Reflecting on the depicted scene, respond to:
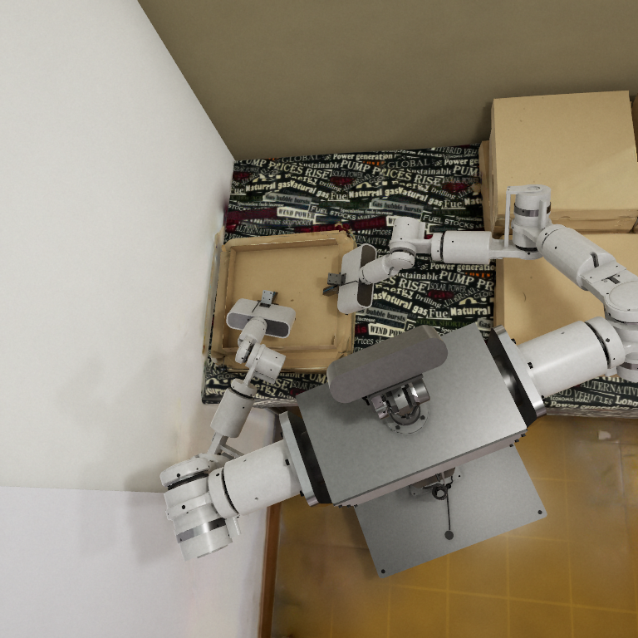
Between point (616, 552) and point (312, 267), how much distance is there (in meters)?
1.450

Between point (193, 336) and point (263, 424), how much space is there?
735mm

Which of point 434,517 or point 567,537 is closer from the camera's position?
point 434,517

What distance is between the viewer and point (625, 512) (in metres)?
1.996

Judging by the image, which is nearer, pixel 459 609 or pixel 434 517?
pixel 434 517

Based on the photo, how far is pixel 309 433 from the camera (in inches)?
34.65

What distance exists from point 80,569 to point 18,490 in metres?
0.258

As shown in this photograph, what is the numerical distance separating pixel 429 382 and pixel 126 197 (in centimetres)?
79.2

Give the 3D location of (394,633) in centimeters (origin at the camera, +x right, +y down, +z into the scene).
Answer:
(26.7, 111.5, 203.1)

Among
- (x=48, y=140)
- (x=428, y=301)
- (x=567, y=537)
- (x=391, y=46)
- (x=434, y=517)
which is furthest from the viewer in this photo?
(x=567, y=537)

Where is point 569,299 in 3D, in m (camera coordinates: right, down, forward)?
(0.585, -0.046, 1.337)

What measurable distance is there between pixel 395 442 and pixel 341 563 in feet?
4.855

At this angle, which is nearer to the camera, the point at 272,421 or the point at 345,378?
the point at 345,378

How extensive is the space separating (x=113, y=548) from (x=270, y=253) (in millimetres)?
862

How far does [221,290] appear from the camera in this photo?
1.648m

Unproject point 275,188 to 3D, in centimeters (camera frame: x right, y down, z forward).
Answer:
(-13.6, -40.7, 178.3)

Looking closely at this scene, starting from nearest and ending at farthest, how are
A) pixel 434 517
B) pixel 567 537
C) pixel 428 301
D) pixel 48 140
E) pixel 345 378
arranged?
pixel 345 378, pixel 48 140, pixel 428 301, pixel 434 517, pixel 567 537

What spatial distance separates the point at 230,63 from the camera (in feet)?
4.771

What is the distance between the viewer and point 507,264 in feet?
4.573

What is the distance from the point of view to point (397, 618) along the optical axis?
2.043 m

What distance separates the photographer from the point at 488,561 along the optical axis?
2.038 metres

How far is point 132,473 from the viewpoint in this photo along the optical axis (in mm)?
1289

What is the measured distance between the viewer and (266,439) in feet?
7.373
